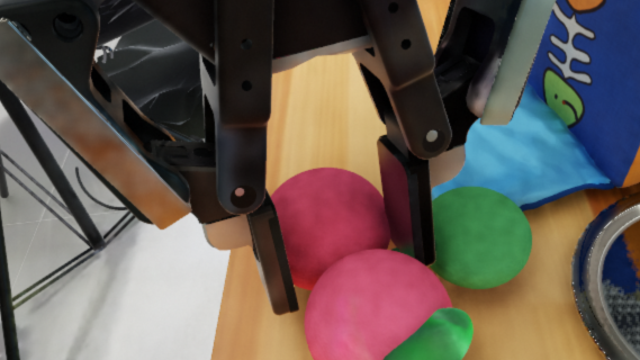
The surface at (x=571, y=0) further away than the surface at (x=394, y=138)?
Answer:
yep
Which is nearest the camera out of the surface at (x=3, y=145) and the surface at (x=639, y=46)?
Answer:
the surface at (x=639, y=46)
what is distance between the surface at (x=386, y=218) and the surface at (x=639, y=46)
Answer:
9.6 centimeters
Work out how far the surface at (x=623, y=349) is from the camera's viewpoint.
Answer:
18.4 centimeters
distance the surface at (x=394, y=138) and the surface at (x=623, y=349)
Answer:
9.5 centimeters
